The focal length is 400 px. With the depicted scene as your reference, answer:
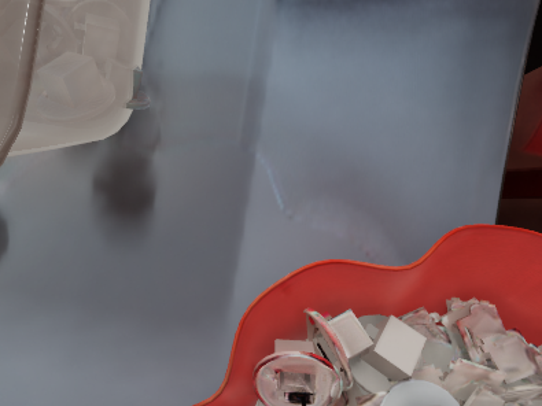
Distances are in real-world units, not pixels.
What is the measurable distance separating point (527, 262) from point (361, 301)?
0.061 metres

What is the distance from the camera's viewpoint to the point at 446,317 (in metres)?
0.182

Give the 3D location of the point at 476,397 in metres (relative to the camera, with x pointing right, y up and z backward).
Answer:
(0.075, -0.072, -0.164)

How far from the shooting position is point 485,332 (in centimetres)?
17.7

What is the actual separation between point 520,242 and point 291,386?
9.9 centimetres

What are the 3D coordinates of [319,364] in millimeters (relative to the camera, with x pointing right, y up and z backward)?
(16, -58, -150)

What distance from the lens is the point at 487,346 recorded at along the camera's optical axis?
17.4 cm

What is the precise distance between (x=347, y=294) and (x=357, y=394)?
0.042 metres

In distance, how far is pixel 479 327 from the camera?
0.177 m

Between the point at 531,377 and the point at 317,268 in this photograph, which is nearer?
the point at 317,268

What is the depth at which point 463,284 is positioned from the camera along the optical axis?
179 mm

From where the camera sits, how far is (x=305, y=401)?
156 millimetres

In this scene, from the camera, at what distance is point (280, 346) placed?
0.162 m

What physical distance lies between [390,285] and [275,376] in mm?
55

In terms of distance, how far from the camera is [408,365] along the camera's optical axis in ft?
0.518

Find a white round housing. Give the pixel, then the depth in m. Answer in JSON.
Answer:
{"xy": [320, 388], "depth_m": 0.155}
